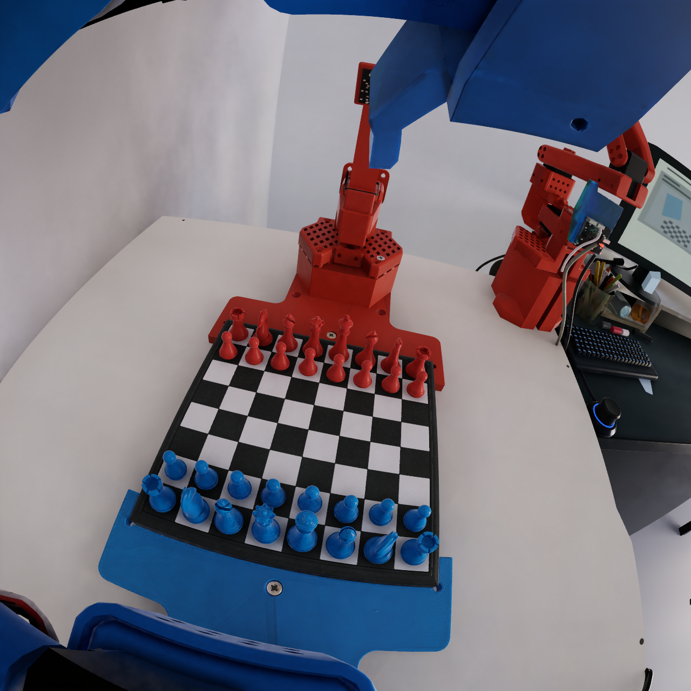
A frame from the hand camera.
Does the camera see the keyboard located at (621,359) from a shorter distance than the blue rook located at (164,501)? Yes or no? No.
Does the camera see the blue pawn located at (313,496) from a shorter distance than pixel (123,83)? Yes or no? Yes.
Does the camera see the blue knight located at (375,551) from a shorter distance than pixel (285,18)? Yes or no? Yes.
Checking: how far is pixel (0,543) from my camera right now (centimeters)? 13.1 cm.
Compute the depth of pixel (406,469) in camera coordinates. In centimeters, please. 22.6 cm.
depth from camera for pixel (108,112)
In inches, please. 10.6 in.
